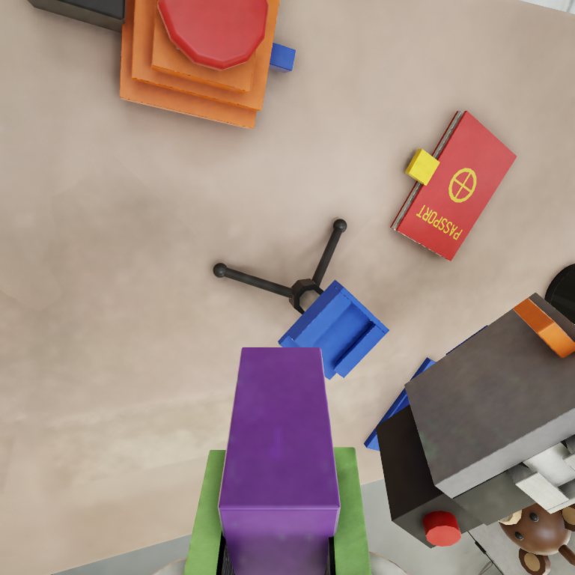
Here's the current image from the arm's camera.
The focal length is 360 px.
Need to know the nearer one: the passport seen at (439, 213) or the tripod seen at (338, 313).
The tripod.
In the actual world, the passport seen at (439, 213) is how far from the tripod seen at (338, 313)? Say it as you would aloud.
Twenty centimetres.
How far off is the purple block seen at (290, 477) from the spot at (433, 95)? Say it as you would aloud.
Thirty-six centimetres.
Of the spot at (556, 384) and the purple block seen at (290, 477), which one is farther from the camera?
The spot at (556, 384).
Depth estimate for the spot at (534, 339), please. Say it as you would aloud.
Twenty-one centimetres.
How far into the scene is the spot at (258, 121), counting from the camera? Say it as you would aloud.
Thirty centimetres.
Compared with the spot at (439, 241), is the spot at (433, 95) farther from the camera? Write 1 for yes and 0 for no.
0
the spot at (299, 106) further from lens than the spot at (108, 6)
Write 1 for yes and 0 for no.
1
